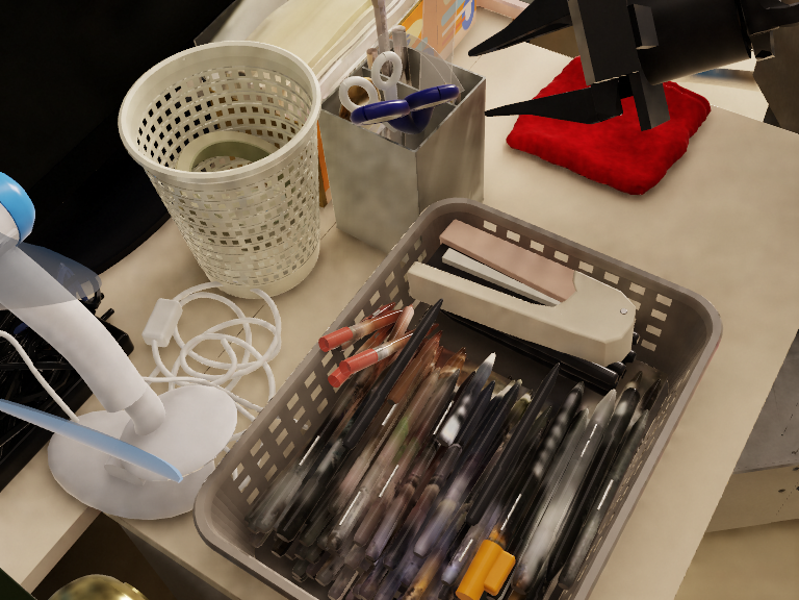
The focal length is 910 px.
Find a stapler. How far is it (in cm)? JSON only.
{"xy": [478, 271], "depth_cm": 62.6}
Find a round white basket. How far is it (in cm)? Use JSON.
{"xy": [274, 271], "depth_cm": 67.6}
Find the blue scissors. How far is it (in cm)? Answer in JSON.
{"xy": [400, 117], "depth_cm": 60.3}
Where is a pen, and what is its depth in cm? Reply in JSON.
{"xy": [570, 536], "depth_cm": 52.4}
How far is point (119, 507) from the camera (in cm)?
59.2
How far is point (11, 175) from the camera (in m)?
0.638
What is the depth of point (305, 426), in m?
0.628
